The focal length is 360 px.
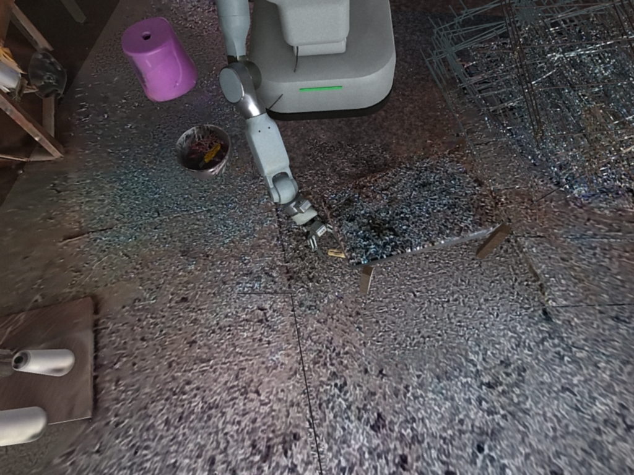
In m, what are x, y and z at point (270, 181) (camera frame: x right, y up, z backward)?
(-0.150, 0.182, -1.184)

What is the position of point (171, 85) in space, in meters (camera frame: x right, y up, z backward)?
(-0.656, 0.683, -1.637)

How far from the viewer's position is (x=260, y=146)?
1128 millimetres

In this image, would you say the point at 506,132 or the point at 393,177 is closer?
the point at 393,177

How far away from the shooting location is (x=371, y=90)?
54.22 inches

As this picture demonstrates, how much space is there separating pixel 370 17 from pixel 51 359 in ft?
5.381

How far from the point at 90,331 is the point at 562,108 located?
5.858 ft

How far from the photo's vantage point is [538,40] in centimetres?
126.9

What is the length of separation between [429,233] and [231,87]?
716 mm

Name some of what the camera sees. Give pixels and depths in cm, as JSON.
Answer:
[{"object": "purple tapered cylinder", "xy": [150, 62], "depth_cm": 152.2}, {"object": "low bench", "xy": [395, 207], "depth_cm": 111.3}, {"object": "round metal container", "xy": [192, 137], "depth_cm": 153.0}, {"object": "white spool", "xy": [28, 431], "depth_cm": 110.1}]

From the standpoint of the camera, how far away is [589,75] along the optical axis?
141.5 cm

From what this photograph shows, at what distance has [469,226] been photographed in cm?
107.1

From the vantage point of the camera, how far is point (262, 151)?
1133 mm

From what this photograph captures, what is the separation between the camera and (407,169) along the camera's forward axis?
1161 mm

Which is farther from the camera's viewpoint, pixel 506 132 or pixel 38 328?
pixel 506 132

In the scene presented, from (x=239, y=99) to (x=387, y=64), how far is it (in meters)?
0.607

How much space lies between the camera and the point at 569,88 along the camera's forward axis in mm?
1149

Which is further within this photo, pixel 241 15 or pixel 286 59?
pixel 286 59
